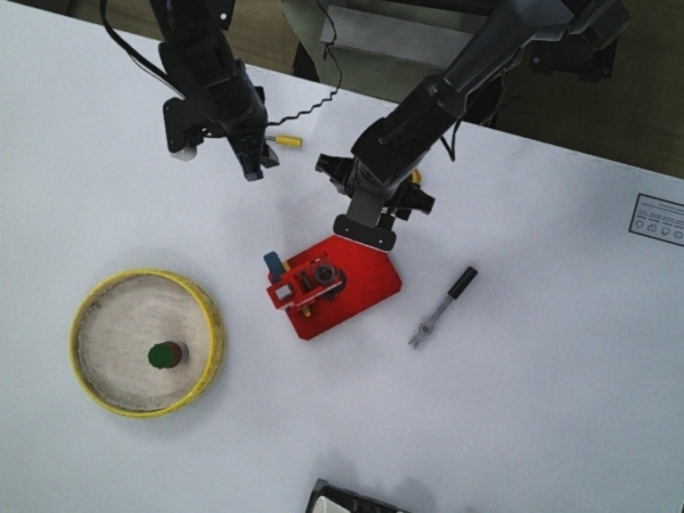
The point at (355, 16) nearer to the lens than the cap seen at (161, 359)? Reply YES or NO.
NO
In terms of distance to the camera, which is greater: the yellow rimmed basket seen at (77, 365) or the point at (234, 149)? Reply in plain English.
The yellow rimmed basket seen at (77, 365), it's more distant.
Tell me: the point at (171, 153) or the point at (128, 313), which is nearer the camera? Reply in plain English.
The point at (171, 153) is nearer.
